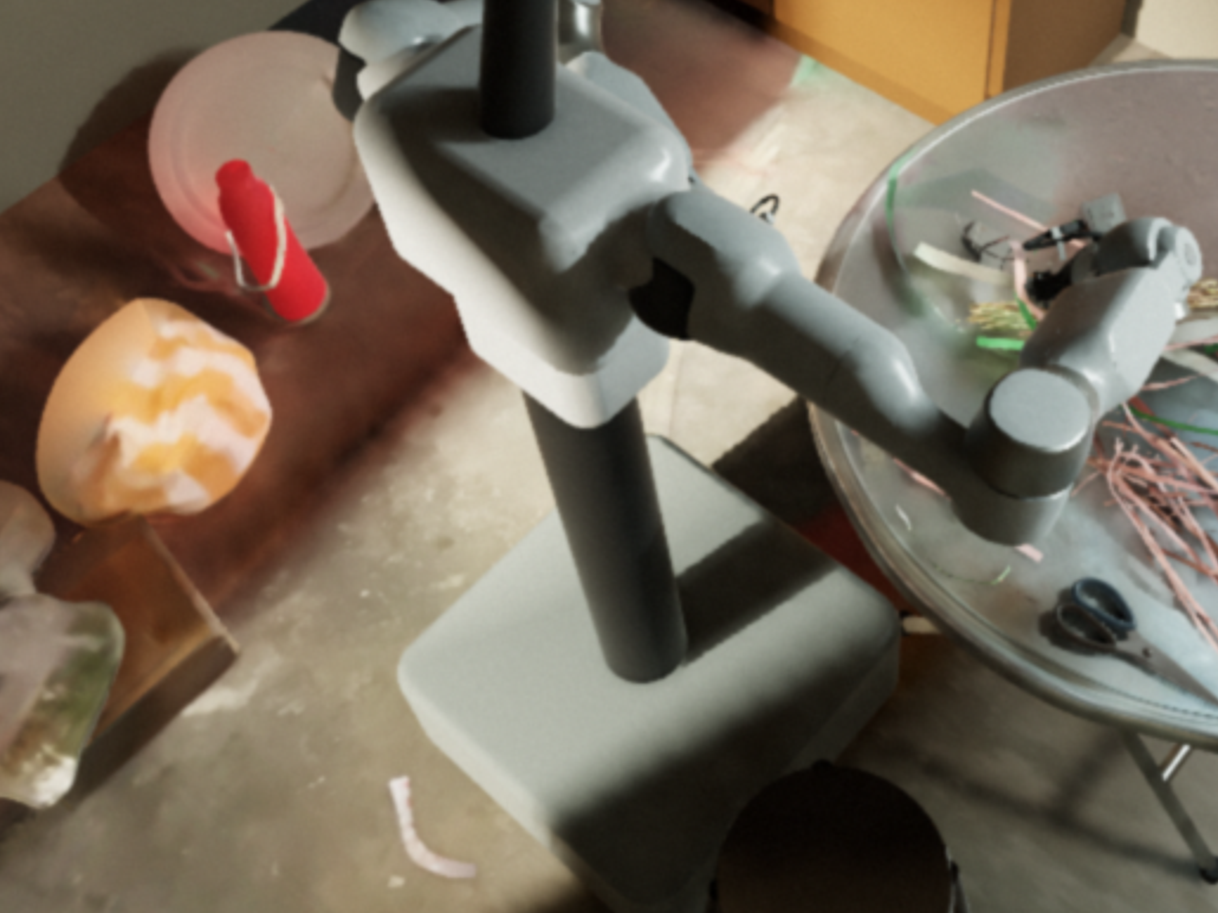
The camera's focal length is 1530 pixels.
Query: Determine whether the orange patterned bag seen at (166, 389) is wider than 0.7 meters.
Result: No.
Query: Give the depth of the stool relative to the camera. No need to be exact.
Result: 1.9 meters.
